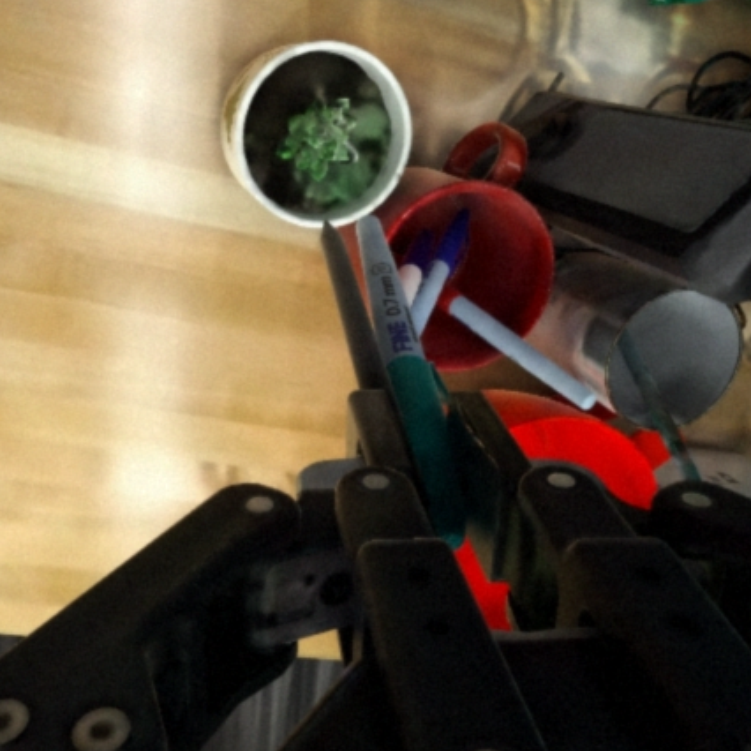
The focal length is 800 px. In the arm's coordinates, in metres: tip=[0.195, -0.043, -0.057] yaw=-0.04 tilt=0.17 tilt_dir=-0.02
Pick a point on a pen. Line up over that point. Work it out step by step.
Pen: at (390, 304)
Where the gripper would land: (396, 416)
Error right in the picture ≈ 0.009 m
Error up in the picture ≈ 0.015 m
Picture right, in the arm's axes = (cos(yaw), sin(yaw)) = (cos(-0.04), sin(-0.04)) = (0.999, -0.040)
Picture up, in the arm's axes = (-sin(yaw), cos(yaw)) = (0.040, 0.999)
Move = error right * picture right + error up * picture up = 0.009 * (0.999, -0.040) + 0.015 * (0.040, 0.999) = (0.010, 0.015) m
New position = tip + move = (0.195, -0.043) + (0.010, 0.015) = (0.205, -0.028) m
Length of the move = sqrt(0.010^2 + 0.015^2) = 0.018 m
Lined up before moving (within 0.02 m)? 0.018 < 0.02, so yes
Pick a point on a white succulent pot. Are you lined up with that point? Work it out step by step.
White succulent pot: at (330, 136)
Where the gripper would land: (396, 416)
Error right in the picture ≈ 0.038 m (measured in the arm's xy plane; from this camera angle, the point appears left of the landing spot)
Error up in the picture ≈ 0.045 m
Picture right, in the arm's axes = (cos(yaw), sin(yaw)) = (cos(-0.04), sin(-0.04)) = (0.999, -0.040)
Picture up, in the arm's axes = (-sin(yaw), cos(yaw)) = (0.040, 0.999)
Move = error right * picture right + error up * picture up = 0.038 * (0.999, -0.040) + 0.045 * (0.040, 0.999) = (0.040, 0.043) m
New position = tip + move = (0.195, -0.043) + (0.040, 0.043) = (0.235, 0.000) m
Length of the move = sqrt(0.040^2 + 0.043^2) = 0.059 m
Lined up (within 0.02 m)? 0.059 >= 0.02, so no
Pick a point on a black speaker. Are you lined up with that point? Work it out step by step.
Black speaker: at (700, 184)
Where the gripper would land: (396, 416)
Error right in the picture ≈ 0.151 m
Error up in the picture ≈ 0.034 m
Picture right, in the arm's axes = (cos(yaw), sin(yaw)) = (cos(-0.04), sin(-0.04)) = (0.999, -0.040)
Picture up, in the arm's axes = (-sin(yaw), cos(yaw)) = (0.040, 0.999)
Move = error right * picture right + error up * picture up = 0.151 * (0.999, -0.040) + 0.034 * (0.040, 0.999) = (0.152, 0.028) m
New position = tip + move = (0.195, -0.043) + (0.152, 0.028) = (0.347, -0.015) m
Length of the move = sqrt(0.152^2 + 0.028^2) = 0.155 m
Lined up (within 0.02 m)? 0.155 >= 0.02, so no
